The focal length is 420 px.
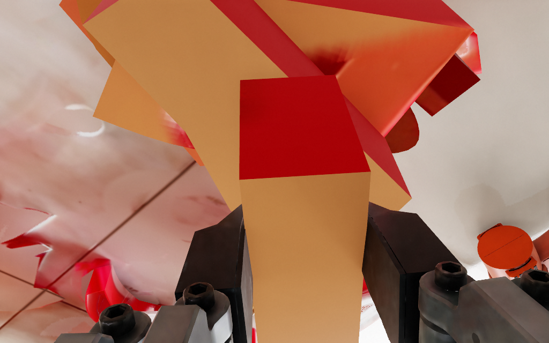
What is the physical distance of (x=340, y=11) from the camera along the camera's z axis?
7.09 inches

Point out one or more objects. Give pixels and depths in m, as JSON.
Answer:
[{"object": "red tan rectangular block", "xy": [295, 207], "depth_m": 0.098}]

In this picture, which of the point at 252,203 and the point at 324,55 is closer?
the point at 252,203

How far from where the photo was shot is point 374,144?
0.194m

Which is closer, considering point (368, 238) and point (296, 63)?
point (368, 238)

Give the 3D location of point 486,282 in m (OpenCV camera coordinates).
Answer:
(0.030, 0.016, 0.060)

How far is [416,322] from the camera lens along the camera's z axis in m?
0.083

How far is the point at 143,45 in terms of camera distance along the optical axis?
0.137 m

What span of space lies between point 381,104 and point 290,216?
0.129m

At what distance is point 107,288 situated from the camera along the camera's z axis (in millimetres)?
545

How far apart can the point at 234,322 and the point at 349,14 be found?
0.476ft

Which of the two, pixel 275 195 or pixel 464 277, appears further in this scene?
pixel 275 195

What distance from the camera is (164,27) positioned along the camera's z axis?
13.4 cm

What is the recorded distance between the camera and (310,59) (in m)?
0.193

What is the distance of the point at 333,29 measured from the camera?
185mm

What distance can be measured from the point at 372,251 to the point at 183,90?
0.288ft

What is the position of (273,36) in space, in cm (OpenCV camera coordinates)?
(0.0, -5.3, 16.5)

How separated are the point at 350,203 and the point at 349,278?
0.098 ft
